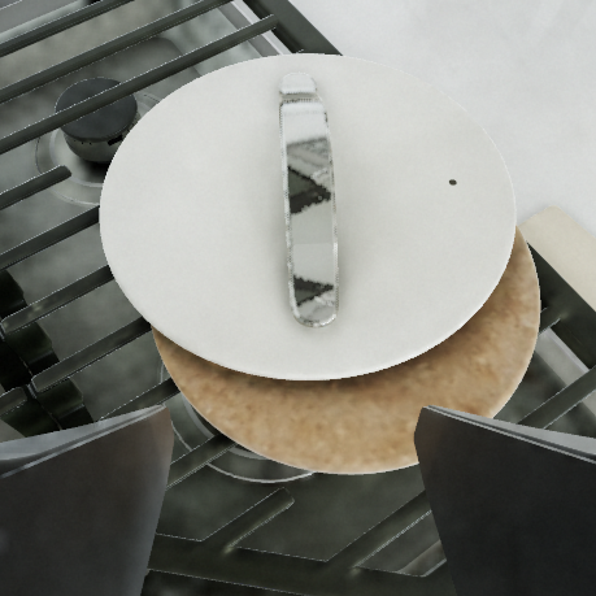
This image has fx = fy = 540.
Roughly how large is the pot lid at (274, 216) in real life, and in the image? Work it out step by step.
Actual size ≈ 19.7 cm
Edges: (100, 216), (515, 216)
Size in pixels = 515 − 100 = 415 px
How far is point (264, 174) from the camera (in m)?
0.27
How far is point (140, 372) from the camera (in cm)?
31.8
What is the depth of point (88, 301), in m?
0.34
